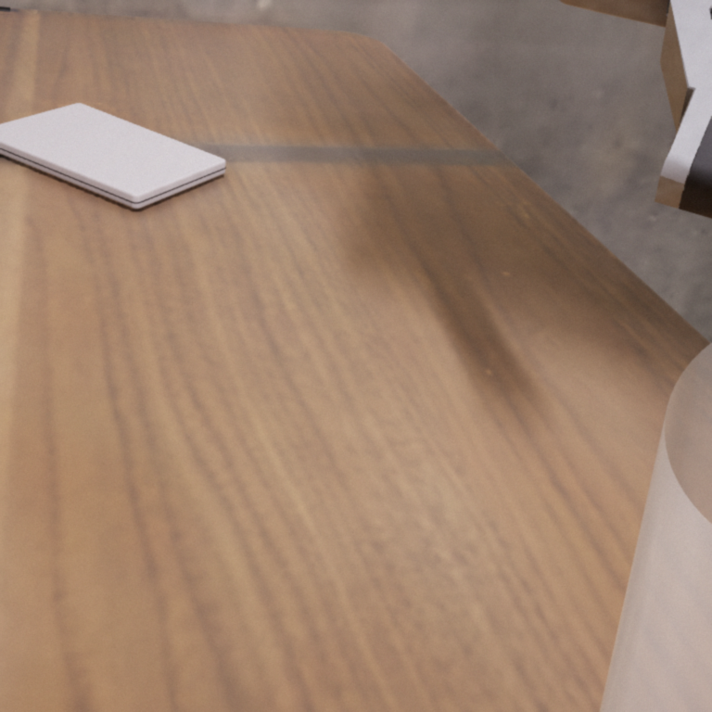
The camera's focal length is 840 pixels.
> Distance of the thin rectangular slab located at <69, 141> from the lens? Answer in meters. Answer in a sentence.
From the lens, the thin rectangular slab located at <69, 141> is about 0.328 m away.
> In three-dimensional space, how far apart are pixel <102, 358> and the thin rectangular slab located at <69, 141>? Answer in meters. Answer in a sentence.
The segment joining pixel <102, 358> and the thin rectangular slab located at <69, 141> has a length of 0.139 m.
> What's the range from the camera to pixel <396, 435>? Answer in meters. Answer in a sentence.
Relative to the camera, pixel <396, 435> sits at a depth of 0.215 m.
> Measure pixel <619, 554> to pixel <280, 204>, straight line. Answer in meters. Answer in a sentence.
The direct distance between pixel <619, 554> and pixel <280, 204> works out to 0.189 m.
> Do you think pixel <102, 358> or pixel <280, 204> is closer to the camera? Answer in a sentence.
Pixel <102, 358> and pixel <280, 204> differ in depth, and the closer of them is pixel <102, 358>.
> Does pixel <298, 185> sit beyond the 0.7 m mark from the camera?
no
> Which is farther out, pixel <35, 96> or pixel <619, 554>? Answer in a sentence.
Of pixel <35, 96> and pixel <619, 554>, the more remote from the camera is pixel <35, 96>.
